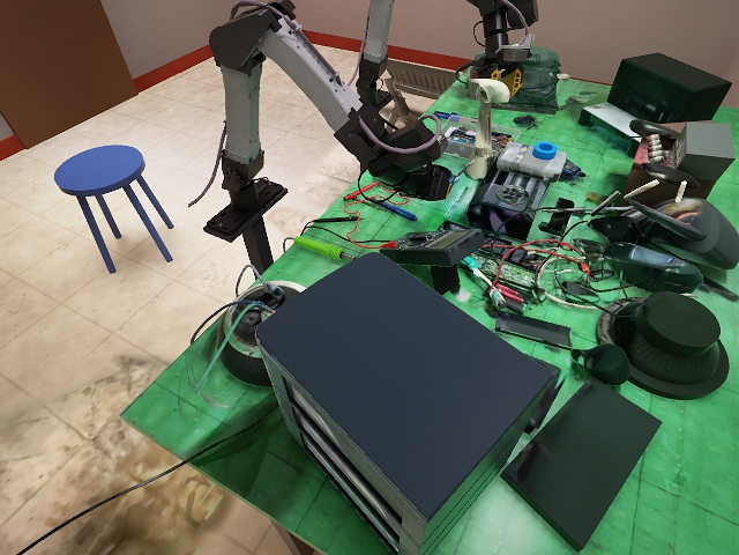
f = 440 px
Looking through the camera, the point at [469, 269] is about 88.3 centimetres away.
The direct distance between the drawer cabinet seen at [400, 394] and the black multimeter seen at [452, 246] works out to 35.6 centimetres.
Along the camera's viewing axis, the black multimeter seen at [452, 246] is 72.9 centimetres out.
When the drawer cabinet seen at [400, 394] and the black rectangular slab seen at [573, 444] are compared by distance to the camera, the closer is the drawer cabinet.
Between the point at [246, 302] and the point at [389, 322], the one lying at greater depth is the point at [246, 302].
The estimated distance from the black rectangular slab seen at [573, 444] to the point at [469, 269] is 37.5 centimetres.
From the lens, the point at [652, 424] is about 63.7 centimetres away.
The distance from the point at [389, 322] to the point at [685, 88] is 108.9 centimetres.
